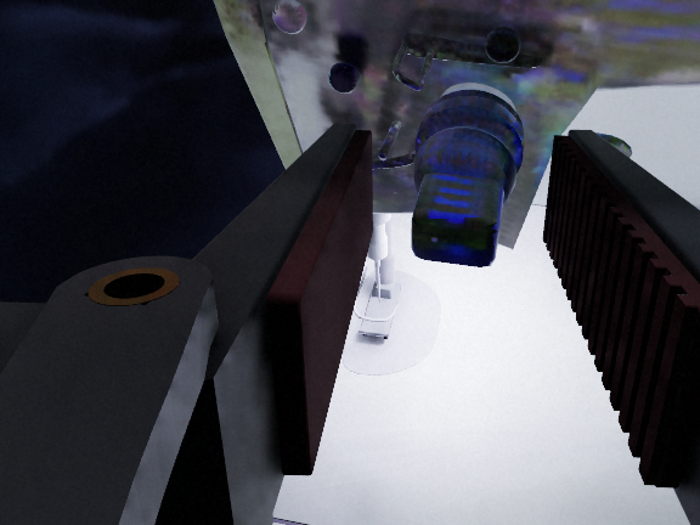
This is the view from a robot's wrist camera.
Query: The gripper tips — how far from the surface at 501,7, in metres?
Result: 0.038 metres
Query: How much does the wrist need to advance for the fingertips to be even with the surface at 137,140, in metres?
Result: 0.163 metres
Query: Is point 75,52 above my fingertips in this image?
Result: yes
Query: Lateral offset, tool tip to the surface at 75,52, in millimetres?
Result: left 174 millimetres
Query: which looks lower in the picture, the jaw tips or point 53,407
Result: point 53,407
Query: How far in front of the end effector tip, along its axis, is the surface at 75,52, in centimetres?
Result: 18.6 centimetres
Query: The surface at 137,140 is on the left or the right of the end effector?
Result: left
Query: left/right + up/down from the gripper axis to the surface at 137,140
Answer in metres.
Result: left 0.141 metres, down 0.030 metres
